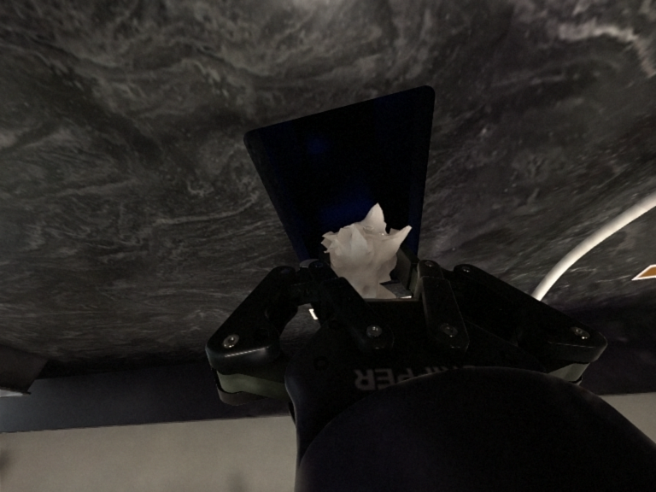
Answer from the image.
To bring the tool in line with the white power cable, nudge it right.
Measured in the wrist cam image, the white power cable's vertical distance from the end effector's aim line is 1.2 in up.
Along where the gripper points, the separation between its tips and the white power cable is 0.2 in.
